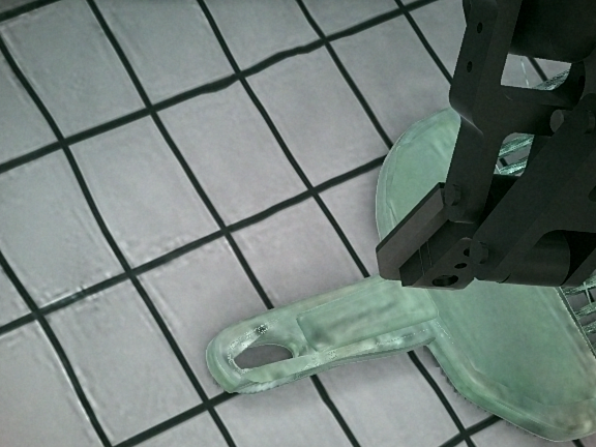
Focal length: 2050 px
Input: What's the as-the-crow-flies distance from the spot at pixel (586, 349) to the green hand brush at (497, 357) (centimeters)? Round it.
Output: My estimate is 4 centimetres.
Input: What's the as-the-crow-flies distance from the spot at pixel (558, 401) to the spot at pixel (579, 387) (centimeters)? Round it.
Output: My estimate is 1 centimetre.
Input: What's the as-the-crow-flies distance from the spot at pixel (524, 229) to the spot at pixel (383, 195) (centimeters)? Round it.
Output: My estimate is 25 centimetres.
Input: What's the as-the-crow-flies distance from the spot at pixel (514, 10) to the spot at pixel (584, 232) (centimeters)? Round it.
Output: My estimate is 5 centimetres.
